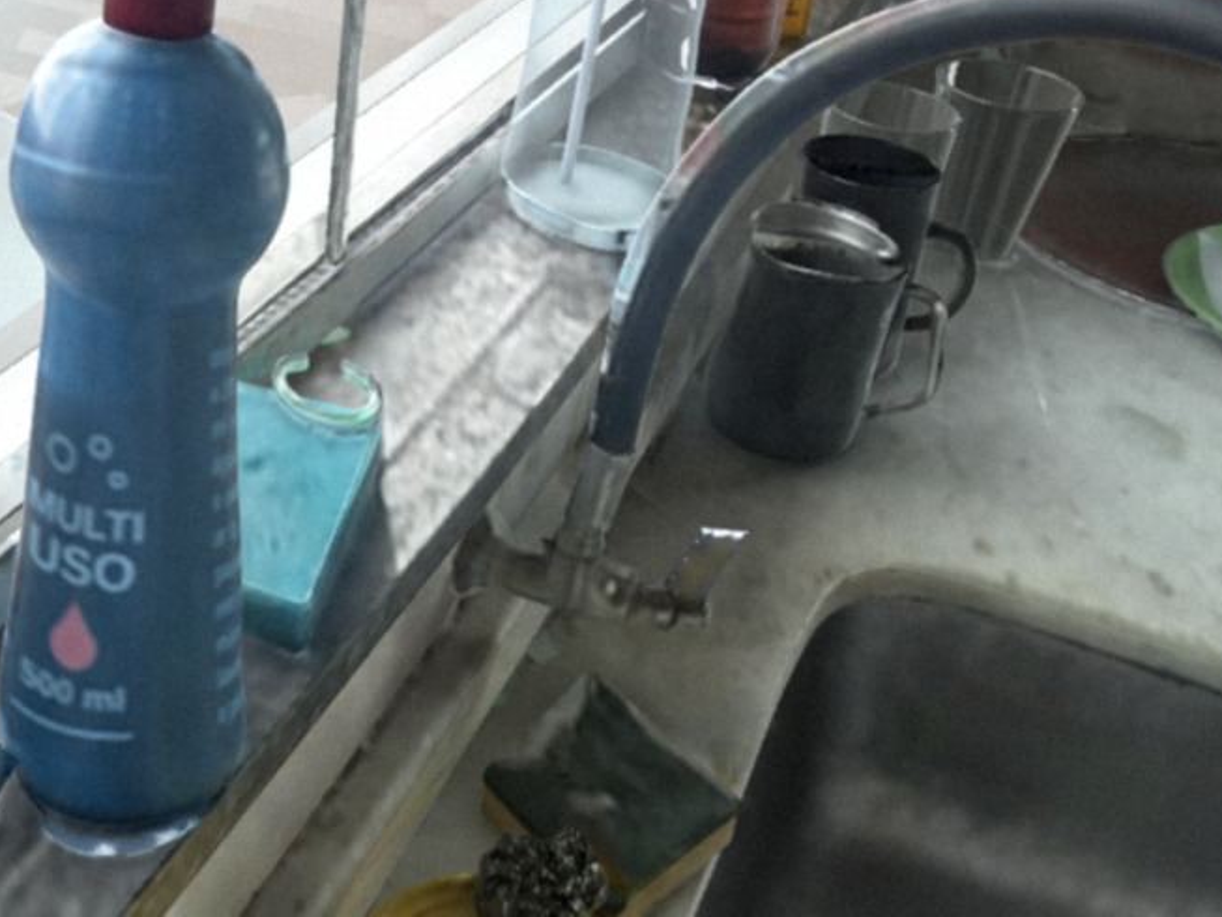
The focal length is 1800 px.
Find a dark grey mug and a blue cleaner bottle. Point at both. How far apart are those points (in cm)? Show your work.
Dark grey mug: at (822, 365), depth ≈ 96.6 cm
Blue cleaner bottle: at (130, 631), depth ≈ 46.5 cm
Offset in the image plane ≈ 28.3 cm
Depth offset = 96.6 - 46.5 = 50.1 cm
Total distance = √(offset in the image plane² + depth offset²) = √(28.3² + 50.1²) = 57.5 cm
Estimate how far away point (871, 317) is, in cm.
96.0
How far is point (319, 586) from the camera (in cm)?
56.6
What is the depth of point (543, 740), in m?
0.743
